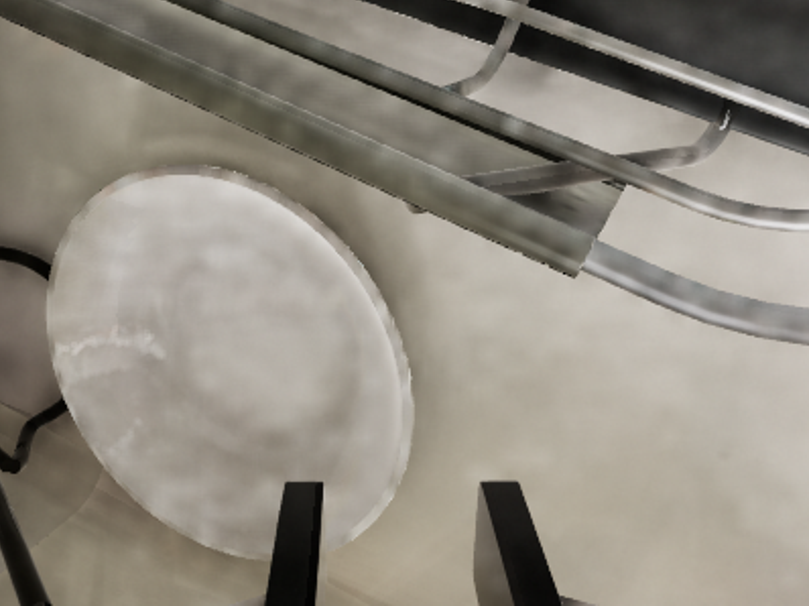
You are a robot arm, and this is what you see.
end effector centering move for the spot at [755, 285]: right 3.9 inches; up 0.7 inches
the white dish at [255, 362] sideways correction: left 1.7 inches
measured depth of the spot at [755, 285]: 7.5 inches
